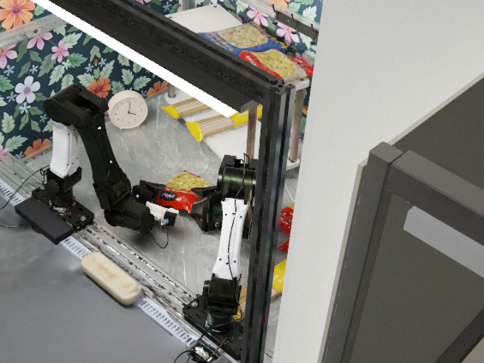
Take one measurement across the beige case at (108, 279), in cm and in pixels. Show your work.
Physical size ≈ 6.6 cm
Edge pixels: (103, 287), (119, 267)
Apparent size = √((119 - 103)² + (287 - 267)²) = 26 px
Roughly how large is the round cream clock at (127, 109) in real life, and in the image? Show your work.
Physical size ≈ 12.4 cm
Edge pixels: (108, 116), (146, 103)
Apparent size = √((146 - 108)² + (116 - 103)²) = 40 px
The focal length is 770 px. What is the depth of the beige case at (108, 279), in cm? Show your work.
Depth = focal length · physical size / apparent size = 770 · 6.6 / 26 = 195.5 cm
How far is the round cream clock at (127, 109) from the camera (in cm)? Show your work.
Depth = focal length · physical size / apparent size = 770 · 12.4 / 40 = 238.7 cm
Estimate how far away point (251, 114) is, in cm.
210.1
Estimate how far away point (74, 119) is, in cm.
183.9
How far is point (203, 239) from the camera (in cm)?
214.8
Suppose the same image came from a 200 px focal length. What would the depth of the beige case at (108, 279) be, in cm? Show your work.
Depth = focal length · physical size / apparent size = 200 · 6.6 / 26 = 50.8 cm
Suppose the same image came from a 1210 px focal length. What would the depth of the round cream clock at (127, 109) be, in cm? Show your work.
Depth = focal length · physical size / apparent size = 1210 · 12.4 / 40 = 375.1 cm
